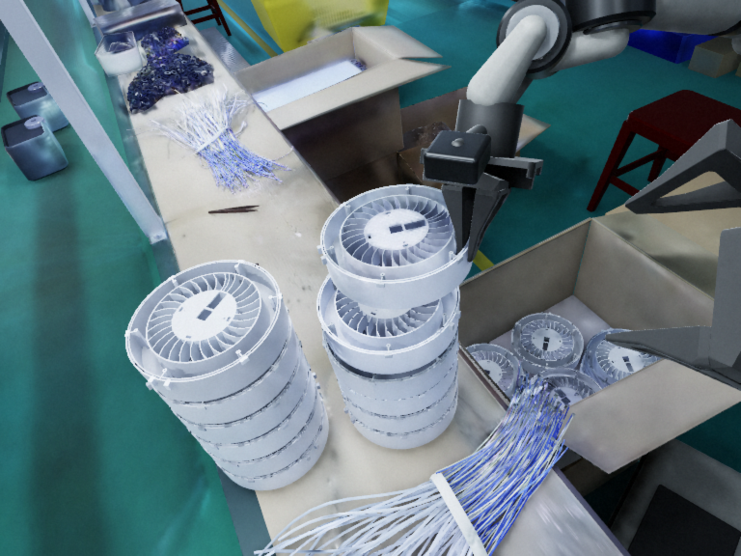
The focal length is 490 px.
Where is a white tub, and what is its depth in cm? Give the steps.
Location: (120, 59)
Endpoints: (97, 58), (138, 49)
Apparent size = sqrt((138 - 97)**2 + (58 - 49)**2) = 42 px
Real size ~ 14.5 cm
Distance = focal length * real size / apparent size = 490 * 14.5 / 42 = 169.2 cm
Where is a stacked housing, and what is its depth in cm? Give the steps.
Location: (172, 339)
Endpoints: (135, 366), (282, 297)
Apparent size = sqrt((282 - 135)**2 + (366 - 297)**2) = 162 px
Real size ~ 15.8 cm
Distance = focal length * real size / apparent size = 490 * 15.8 / 162 = 47.8 cm
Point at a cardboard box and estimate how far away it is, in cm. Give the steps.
Location: (370, 129)
Endpoints: (328, 36), (379, 158)
Apparent size = sqrt((379 - 328)**2 + (158 - 36)**2) = 132 px
Real size ~ 48.0 cm
Distance = focal length * real size / apparent size = 490 * 48.0 / 132 = 178.2 cm
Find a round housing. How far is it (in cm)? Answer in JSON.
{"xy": [370, 268], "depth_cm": 47.6}
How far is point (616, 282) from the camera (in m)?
1.11
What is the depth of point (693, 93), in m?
1.67
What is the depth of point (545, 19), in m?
0.38
